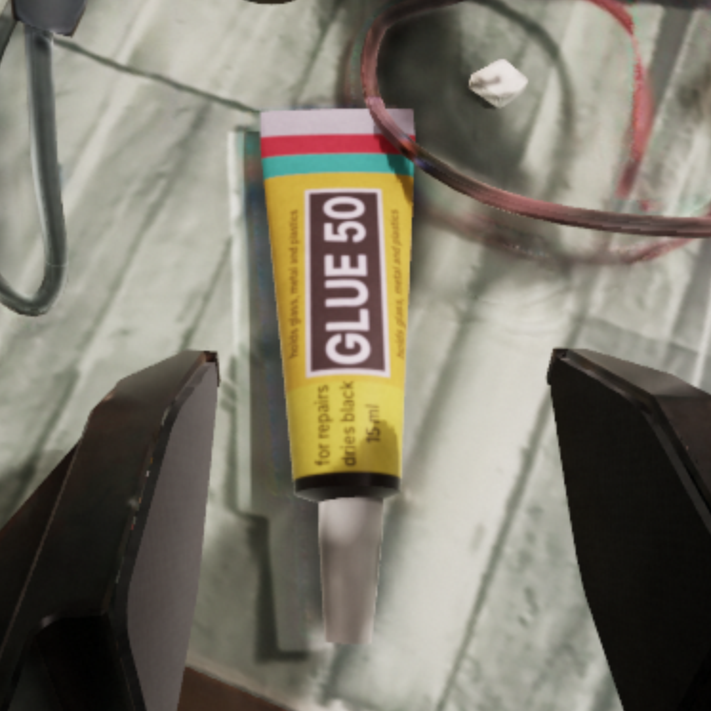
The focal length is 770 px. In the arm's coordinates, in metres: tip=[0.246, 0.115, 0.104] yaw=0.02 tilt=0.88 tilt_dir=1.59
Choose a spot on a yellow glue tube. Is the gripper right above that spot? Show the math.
Yellow glue tube: pixel (336, 391)
Where the gripper would land: (381, 409)
Error right in the picture ≈ -0.008 m
Error up in the picture ≈ 0.003 m
Picture right, in the arm's axes = (cos(yaw), sin(yaw)) = (cos(0.02), sin(0.02)) = (1.000, 0.020)
Picture up, in the arm's axes = (-sin(yaw), cos(yaw)) = (-0.020, 1.000)
Move = error right × picture right + error up × picture up = -0.008 × (1.000, 0.020) + 0.003 × (-0.020, 1.000) = (-0.008, 0.003) m
Goal = tip + move = (0.246, 0.115) + (-0.008, 0.003) = (0.238, 0.118) m
Length of the move = √((-0.008)² + 0.003²) = 0.009 m
Lined up (within 0.02 m)? 0.009 < 0.02, so yes
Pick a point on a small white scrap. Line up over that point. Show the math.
Small white scrap: pixel (498, 90)
Where the gripper would land: (381, 409)
Error right in the picture ≈ 0.026 m
Error up in the picture ≈ 0.073 m
Picture right, in the arm's axes = (cos(yaw), sin(yaw)) = (cos(0.02), sin(0.02)) = (1.000, 0.020)
Picture up, in the arm's axes = (-sin(yaw), cos(yaw)) = (-0.020, 1.000)
Move = error right × picture right + error up × picture up = 0.026 × (1.000, 0.020) + 0.073 × (-0.020, 1.000) = (0.025, 0.074) m
Goal = tip + move = (0.246, 0.115) + (0.025, 0.074) = (0.271, 0.189) m
Length of the move = √(0.025² + 0.074²) = 0.078 m
Lined up before the move (within 0.02 m)? 0.078 ≥ 0.02, so no
